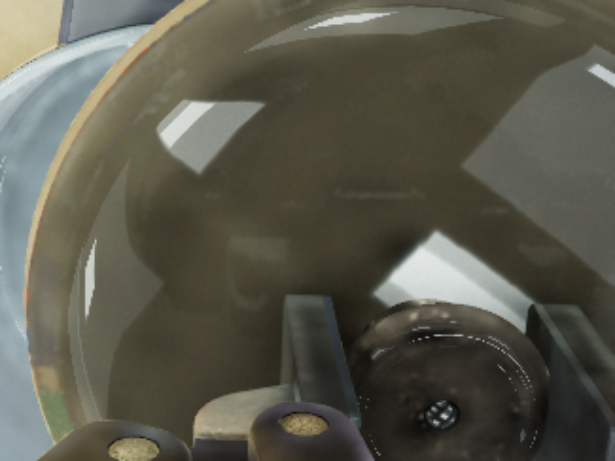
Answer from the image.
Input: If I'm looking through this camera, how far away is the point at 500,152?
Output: 16.7 cm
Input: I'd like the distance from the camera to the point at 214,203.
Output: 16.7 cm
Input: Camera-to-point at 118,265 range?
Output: 17.0 cm
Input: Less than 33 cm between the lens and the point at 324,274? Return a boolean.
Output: true
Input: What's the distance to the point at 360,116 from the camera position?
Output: 16.4 cm
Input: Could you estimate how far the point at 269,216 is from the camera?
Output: 16.7 cm
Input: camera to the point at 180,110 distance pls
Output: 16.4 cm
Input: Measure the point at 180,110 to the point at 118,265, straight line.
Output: 2.5 cm
